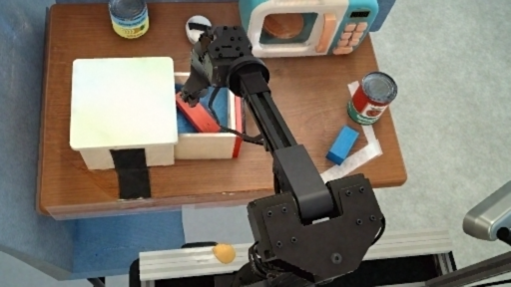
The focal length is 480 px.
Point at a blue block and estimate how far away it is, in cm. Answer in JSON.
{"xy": [344, 136], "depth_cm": 81.3}
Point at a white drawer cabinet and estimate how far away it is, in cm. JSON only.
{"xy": [117, 128], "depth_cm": 68.7}
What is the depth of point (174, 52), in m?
0.872
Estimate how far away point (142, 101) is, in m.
0.710
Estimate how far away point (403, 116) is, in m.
1.663
